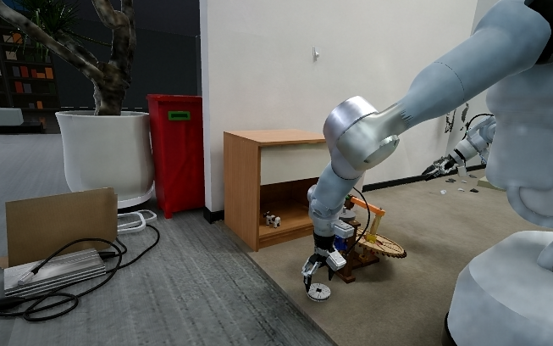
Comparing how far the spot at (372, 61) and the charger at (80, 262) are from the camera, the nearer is the charger at (80, 262).
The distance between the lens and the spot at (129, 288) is 92.9 centimetres.
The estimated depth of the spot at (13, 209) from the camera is 94.5 centimetres.
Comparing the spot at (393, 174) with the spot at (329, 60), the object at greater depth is the spot at (393, 174).
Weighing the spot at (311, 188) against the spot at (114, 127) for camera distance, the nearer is the spot at (311, 188).
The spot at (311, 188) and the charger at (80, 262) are 82.0 centimetres apart.
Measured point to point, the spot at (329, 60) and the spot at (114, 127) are 111.7 centimetres apart.
